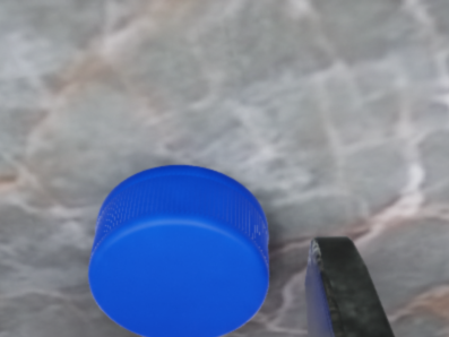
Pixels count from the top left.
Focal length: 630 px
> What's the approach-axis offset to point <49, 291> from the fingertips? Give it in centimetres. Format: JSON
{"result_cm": 1}
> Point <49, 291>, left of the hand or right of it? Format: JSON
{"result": "left"}
